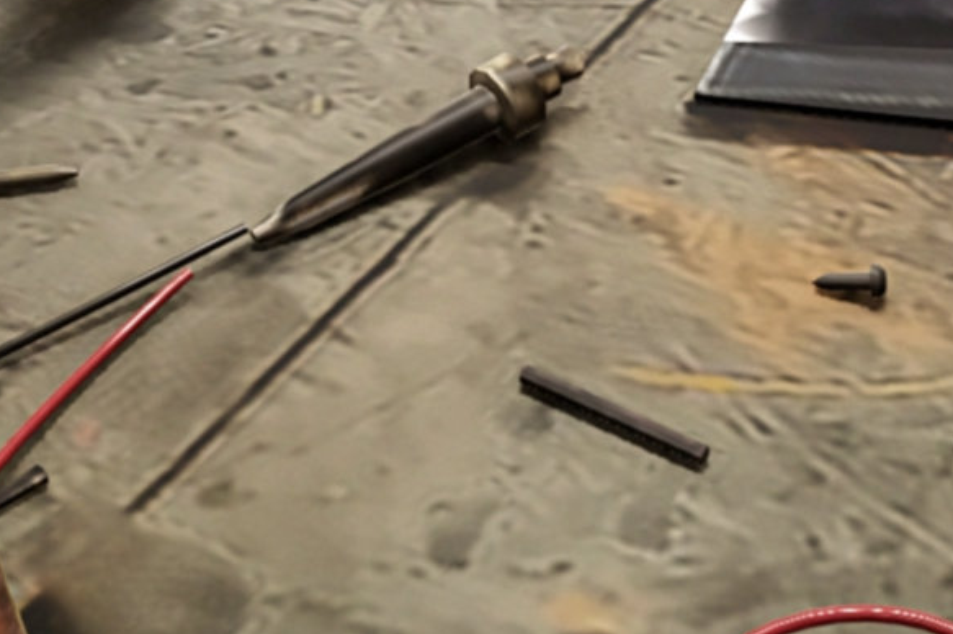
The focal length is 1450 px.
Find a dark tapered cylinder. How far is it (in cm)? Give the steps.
Position in the image: (535, 80)
Endpoints: (254, 241), (585, 52)
Size in pixels = √((585 − 254)² + (241 − 52)²) = 381 px
Real size ≈ 9.4 cm
Depth = focal length × real size ÷ size in pixels = 1450 × 9.4 ÷ 381 = 35.8 cm
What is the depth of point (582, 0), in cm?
41.9
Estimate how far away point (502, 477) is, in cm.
26.9
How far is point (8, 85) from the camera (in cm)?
38.4
